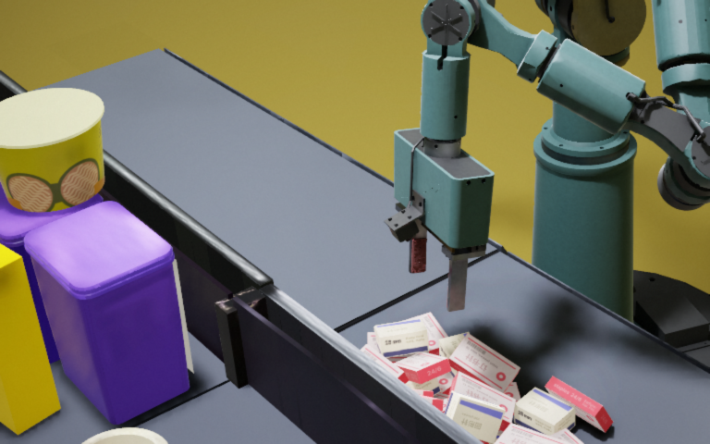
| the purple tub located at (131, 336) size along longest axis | 0.2 m |
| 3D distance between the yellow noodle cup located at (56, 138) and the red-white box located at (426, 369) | 0.5 m |
